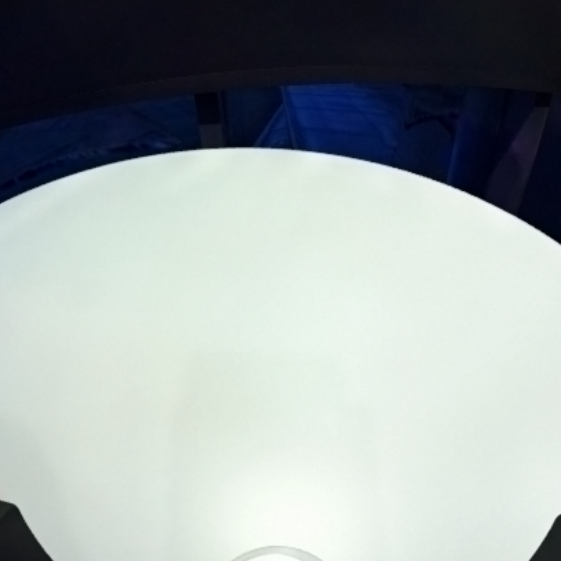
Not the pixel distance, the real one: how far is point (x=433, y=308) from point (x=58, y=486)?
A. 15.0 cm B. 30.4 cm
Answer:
B. 30.4 cm
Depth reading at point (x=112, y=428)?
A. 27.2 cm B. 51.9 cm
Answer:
A. 27.2 cm
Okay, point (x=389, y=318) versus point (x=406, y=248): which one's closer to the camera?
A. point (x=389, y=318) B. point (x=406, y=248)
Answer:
A. point (x=389, y=318)
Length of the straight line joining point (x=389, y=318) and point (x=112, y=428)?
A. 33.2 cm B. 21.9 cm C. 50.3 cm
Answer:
B. 21.9 cm
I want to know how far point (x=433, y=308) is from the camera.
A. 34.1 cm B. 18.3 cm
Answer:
A. 34.1 cm
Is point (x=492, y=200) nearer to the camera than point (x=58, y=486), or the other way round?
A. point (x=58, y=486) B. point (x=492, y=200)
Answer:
A. point (x=58, y=486)
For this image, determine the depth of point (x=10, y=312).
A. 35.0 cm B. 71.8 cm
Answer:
A. 35.0 cm
